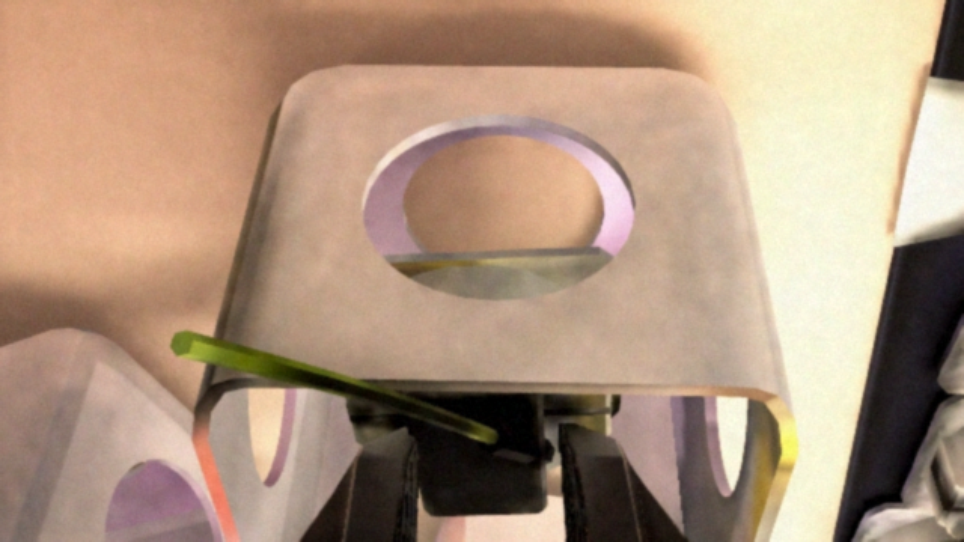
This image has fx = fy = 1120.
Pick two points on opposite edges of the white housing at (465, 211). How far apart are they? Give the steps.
Actual size ≈ 8.6 cm
Endpoints: (268, 127), (781, 346)
Size in pixels = sqrt((781 - 268)^2 + (346 - 127)^2) = 558 px
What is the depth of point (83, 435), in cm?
22.5
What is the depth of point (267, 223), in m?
0.162
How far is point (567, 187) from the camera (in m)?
0.219
